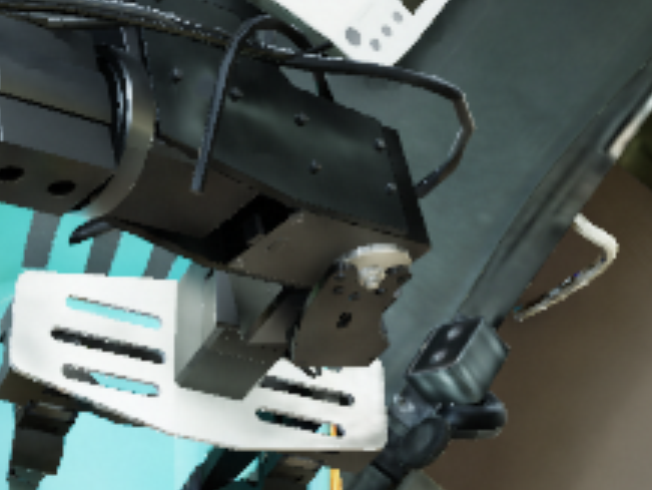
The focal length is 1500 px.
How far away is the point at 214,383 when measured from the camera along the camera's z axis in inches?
21.48

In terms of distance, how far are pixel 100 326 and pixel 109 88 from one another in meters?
0.169

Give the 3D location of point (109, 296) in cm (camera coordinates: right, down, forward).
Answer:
(-8.0, 1.9, 55.8)

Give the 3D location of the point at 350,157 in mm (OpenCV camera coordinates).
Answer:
(7, -26, 453)

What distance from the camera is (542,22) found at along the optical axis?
1.030 meters

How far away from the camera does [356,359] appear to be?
515 mm

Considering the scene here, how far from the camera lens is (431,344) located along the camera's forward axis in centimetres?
85.4

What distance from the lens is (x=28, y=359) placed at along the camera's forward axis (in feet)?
1.727

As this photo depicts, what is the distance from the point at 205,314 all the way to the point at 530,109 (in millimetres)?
499

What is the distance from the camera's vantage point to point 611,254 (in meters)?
1.037

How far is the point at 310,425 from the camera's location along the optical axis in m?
0.589

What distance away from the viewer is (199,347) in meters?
0.530

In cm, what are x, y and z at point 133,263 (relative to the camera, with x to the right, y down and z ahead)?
(-10.1, 1.0, 79.1)

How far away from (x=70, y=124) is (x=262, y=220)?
0.243ft

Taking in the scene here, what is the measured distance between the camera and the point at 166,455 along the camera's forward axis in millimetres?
775

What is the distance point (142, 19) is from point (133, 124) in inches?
1.10
